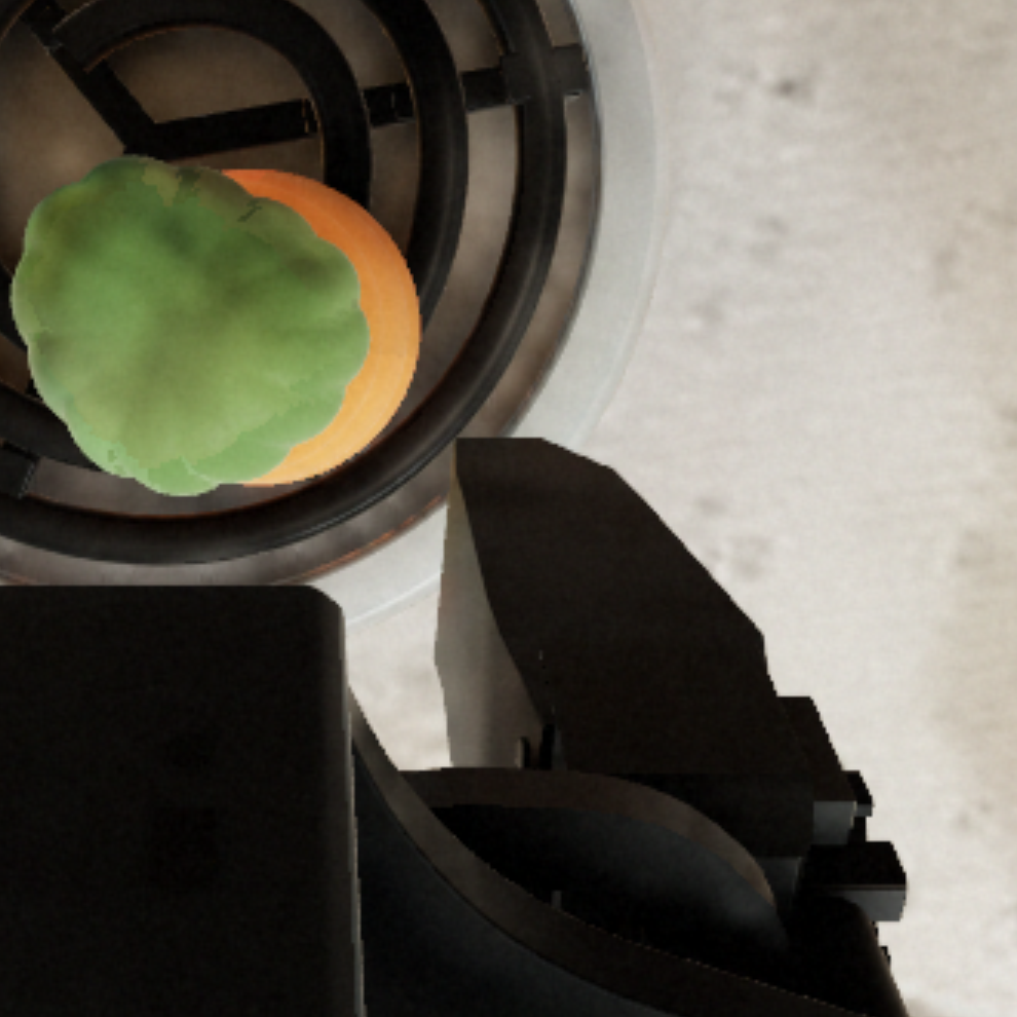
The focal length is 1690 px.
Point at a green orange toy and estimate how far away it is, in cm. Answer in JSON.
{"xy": [226, 346], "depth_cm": 16.4}
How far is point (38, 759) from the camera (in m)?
0.065
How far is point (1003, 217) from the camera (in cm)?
22.8
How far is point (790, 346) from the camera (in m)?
0.229
